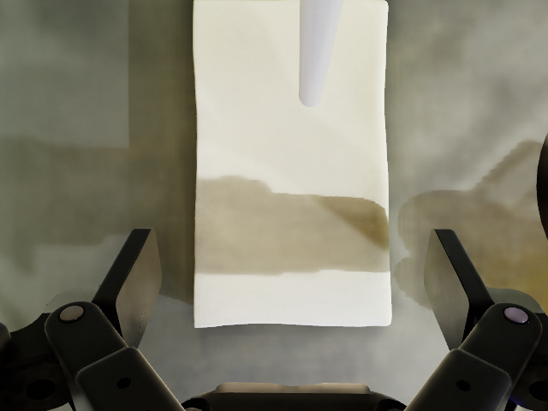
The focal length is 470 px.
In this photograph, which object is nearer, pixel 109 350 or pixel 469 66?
pixel 109 350

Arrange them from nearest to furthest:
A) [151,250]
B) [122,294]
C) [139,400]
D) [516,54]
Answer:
[139,400] → [122,294] → [151,250] → [516,54]

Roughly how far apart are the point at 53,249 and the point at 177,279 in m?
0.050

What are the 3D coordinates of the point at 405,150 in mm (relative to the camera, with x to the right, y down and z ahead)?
(51, -22, 180)

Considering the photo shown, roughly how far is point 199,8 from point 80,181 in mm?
80

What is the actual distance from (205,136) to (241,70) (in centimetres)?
2.6

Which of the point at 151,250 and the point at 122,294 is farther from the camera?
the point at 151,250

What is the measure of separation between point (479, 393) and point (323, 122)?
103 millimetres

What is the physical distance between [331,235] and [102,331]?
0.272 feet

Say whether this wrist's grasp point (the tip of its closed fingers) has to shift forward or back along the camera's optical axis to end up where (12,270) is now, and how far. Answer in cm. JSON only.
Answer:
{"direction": "forward", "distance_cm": 2.4}

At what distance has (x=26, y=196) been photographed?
0.186 meters

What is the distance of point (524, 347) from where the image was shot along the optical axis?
0.309ft

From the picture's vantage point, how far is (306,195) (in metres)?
0.160

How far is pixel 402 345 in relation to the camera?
180mm

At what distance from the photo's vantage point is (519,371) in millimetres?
90

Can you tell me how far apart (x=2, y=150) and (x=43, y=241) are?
0.128 ft

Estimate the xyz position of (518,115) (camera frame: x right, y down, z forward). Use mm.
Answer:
(96, -35, 179)

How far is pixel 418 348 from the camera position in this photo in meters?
0.180

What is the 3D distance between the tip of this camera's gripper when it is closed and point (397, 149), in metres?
0.055

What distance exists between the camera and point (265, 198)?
0.161m

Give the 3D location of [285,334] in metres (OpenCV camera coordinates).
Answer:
(0.005, 0.050, 0.182)

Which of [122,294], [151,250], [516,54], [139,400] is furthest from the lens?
[516,54]

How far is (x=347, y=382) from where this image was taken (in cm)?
18.1

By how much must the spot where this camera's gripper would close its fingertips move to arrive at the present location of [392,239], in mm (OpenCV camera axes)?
(40, 4, 18)

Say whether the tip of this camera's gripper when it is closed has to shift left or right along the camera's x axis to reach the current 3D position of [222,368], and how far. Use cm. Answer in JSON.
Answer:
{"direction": "left", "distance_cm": 2.7}

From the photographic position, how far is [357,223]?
0.159m

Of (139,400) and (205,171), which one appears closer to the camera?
(139,400)
